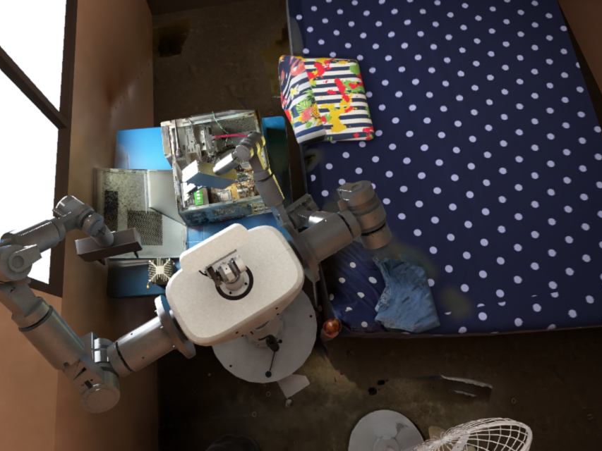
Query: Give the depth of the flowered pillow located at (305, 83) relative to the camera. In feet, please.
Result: 7.3
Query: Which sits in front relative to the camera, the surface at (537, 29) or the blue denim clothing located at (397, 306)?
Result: blue denim clothing located at (397, 306)
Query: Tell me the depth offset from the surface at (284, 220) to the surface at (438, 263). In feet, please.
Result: 1.4
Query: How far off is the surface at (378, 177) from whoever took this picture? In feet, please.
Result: 7.0
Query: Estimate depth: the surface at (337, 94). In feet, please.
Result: 7.2
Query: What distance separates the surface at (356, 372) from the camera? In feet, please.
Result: 7.5
